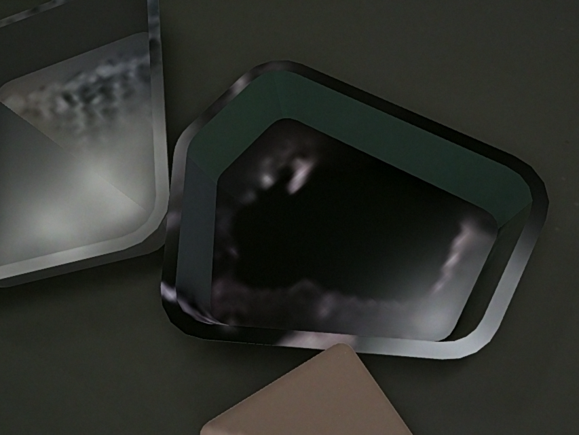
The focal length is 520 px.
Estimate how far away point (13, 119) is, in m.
0.246
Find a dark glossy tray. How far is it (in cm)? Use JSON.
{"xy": [368, 193], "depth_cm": 20.5}
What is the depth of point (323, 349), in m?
0.158
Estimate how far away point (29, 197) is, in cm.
22.6
